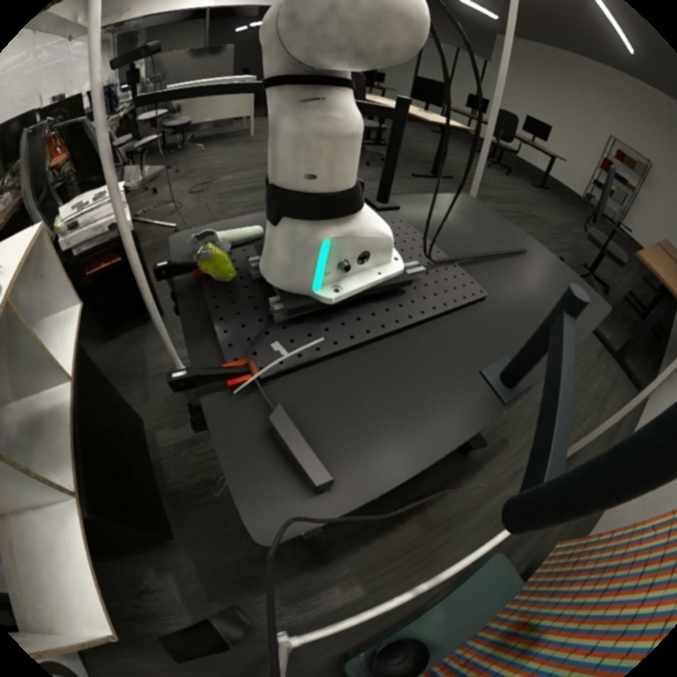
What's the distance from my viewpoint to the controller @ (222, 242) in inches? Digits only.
19.4

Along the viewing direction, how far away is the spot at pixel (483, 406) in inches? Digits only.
14.6

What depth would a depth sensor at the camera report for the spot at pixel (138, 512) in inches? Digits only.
25.2

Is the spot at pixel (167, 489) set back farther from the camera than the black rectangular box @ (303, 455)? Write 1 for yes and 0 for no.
1

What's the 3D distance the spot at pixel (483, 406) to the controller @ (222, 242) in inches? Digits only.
19.3

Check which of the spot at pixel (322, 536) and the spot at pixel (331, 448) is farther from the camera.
spot at pixel (322, 536)

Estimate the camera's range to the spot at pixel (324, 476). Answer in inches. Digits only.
10.7

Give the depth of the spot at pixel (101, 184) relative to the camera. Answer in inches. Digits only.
49.4

